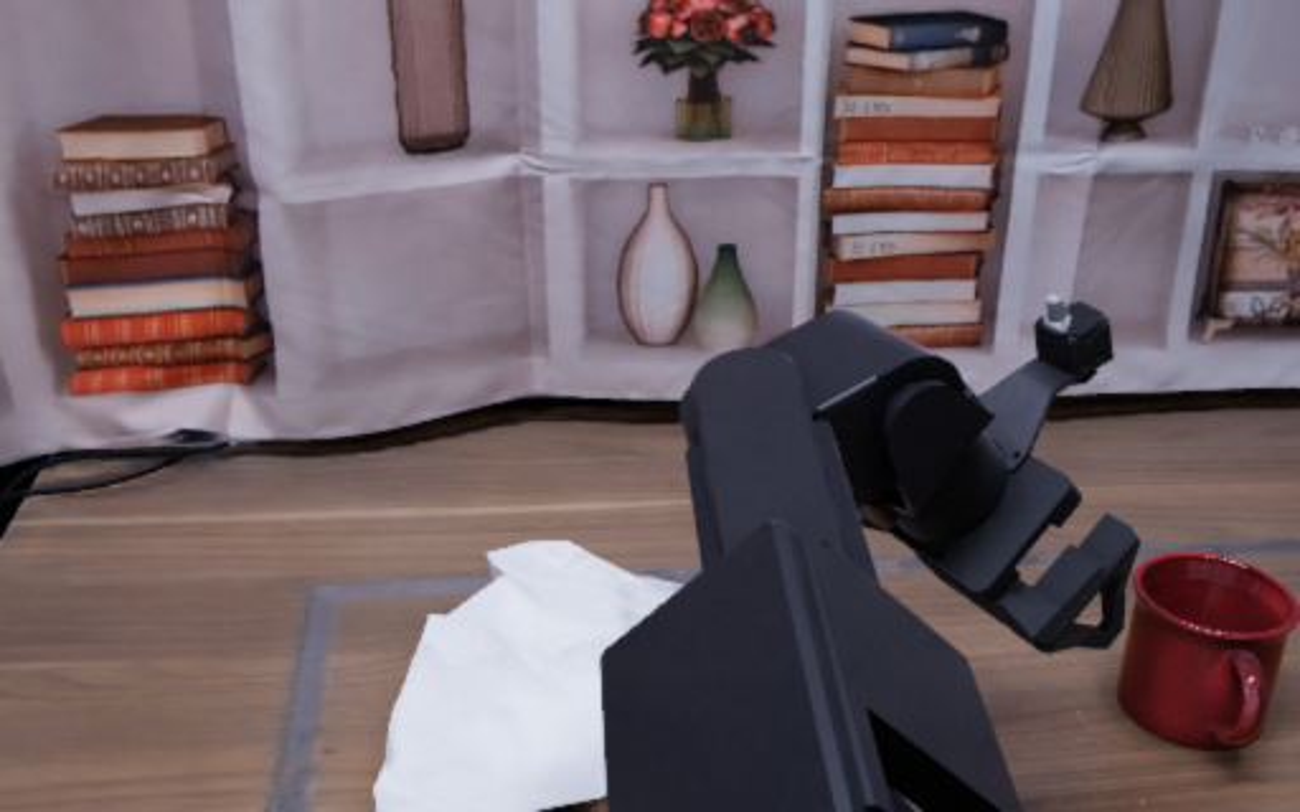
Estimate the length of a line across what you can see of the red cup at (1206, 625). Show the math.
True size ~ 11.4 cm
Opposite edges: (1169, 743), (1228, 558)
Size in the image = sqrt((1228 - 1169)**2 + (743 - 558)**2) = 194 px
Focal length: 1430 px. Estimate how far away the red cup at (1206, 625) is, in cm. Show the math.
Distance from the camera = focal length * true size / size in the image = 1430 * 11.4 / 194 = 84.0 cm
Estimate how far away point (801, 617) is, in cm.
39.9
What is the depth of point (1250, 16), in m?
1.07
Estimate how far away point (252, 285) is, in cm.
101.7
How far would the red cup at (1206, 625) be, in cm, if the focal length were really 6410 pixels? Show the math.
Distance from the camera = focal length * true size / size in the image = 6410 * 11.4 / 194 = 376.7 cm
